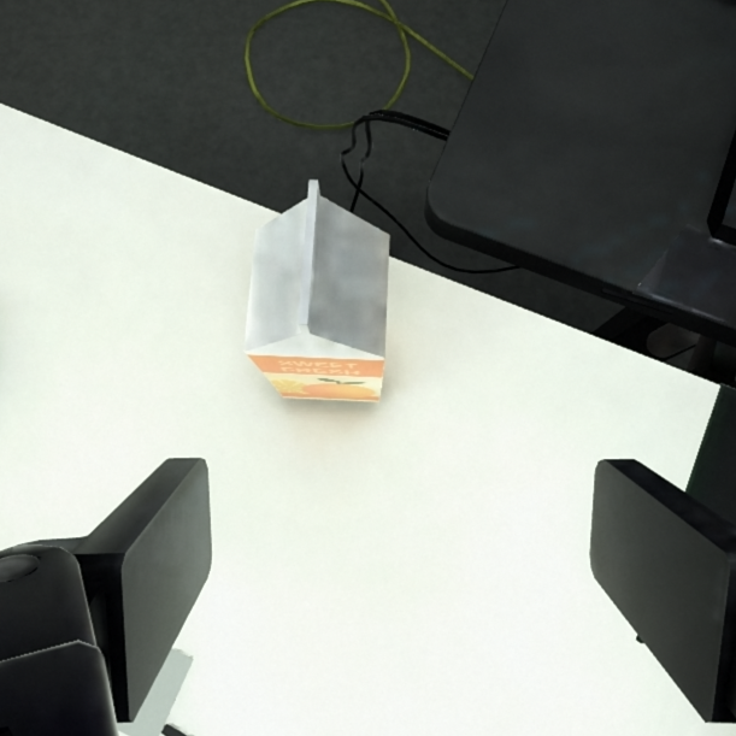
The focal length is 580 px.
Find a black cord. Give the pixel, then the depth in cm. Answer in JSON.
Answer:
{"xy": [421, 129], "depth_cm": 31.0}

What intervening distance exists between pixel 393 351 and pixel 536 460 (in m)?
0.07

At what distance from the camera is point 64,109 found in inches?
45.75

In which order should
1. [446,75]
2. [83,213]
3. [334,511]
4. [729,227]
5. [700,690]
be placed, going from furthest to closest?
[446,75] > [729,227] > [83,213] > [334,511] > [700,690]

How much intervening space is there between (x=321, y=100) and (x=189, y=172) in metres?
0.30

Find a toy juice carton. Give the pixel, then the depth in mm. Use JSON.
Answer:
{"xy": [299, 270], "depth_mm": 146}

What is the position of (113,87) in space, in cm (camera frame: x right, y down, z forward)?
(-51.6, -56.9, 117.3)

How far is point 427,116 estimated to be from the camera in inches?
45.46

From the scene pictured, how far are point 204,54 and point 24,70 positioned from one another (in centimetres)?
36.9

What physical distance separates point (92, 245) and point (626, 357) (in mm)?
232

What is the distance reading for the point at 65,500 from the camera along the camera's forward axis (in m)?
0.23

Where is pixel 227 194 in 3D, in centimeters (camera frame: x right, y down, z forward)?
(-6.3, -7.7, 25.7)

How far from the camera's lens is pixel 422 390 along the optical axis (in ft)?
0.78

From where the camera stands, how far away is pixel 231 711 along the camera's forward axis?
8.24 inches

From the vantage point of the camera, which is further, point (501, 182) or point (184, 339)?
point (501, 182)

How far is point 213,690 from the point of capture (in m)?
0.21

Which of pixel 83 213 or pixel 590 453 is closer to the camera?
pixel 590 453

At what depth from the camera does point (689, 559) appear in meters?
0.07

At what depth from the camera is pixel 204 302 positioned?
24.5 cm
